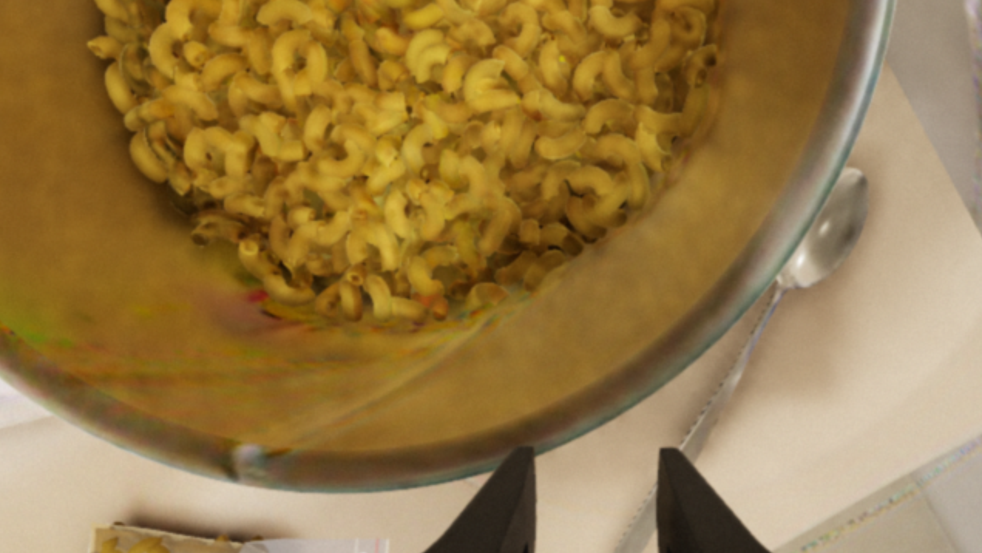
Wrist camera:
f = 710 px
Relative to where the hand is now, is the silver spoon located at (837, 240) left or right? Right
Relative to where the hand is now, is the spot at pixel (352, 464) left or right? Left
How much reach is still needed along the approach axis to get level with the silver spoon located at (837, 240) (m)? 0.135 meters
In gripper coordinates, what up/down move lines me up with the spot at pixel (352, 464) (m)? 0.011 meters down
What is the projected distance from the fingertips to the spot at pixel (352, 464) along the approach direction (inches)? 0.5 inches
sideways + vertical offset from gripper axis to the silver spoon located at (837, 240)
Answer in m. 0.083 meters to the right, 0.016 meters down
